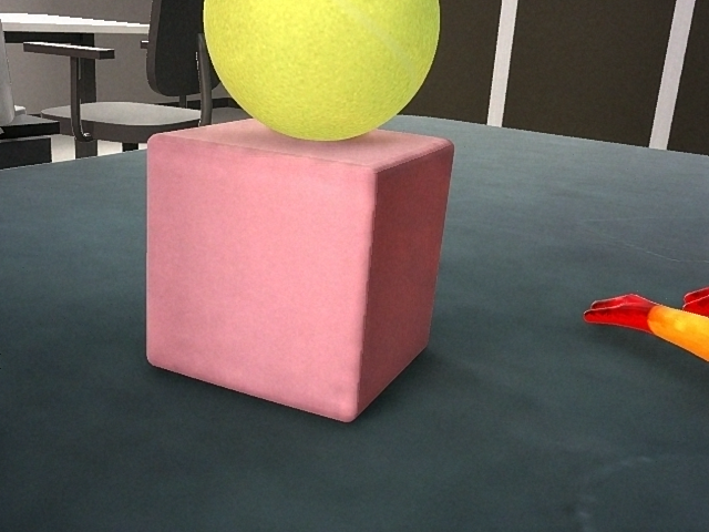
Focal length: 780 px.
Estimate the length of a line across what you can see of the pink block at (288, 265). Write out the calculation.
True size ≈ 8.9 cm
Edge pixels: (147, 246), (435, 285)
Size in the image = √((435 − 147)² + (285 − 246)²) = 291 px
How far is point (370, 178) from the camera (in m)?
0.19
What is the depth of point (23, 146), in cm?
58.4
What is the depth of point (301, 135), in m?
0.22
